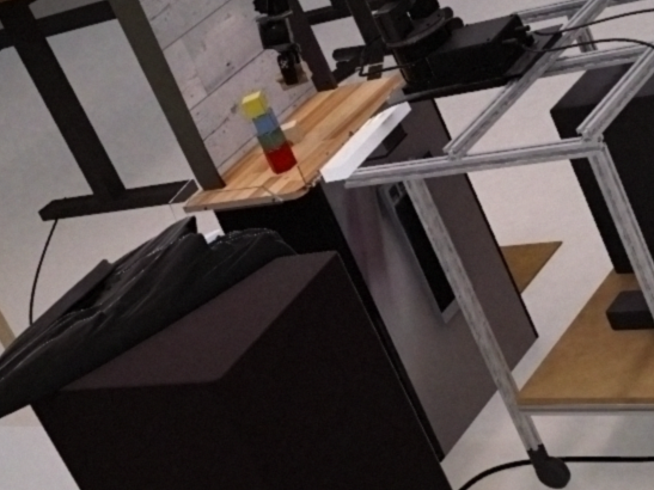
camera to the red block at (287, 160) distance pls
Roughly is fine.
Around 8 feet.
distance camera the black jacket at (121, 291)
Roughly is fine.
Around 7 feet.
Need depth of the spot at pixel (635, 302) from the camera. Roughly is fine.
Around 7 feet.
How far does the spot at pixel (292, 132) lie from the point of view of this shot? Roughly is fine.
Around 8 feet.
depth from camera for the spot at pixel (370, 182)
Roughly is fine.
Around 7 feet.
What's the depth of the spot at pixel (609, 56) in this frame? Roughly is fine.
Around 7 feet.
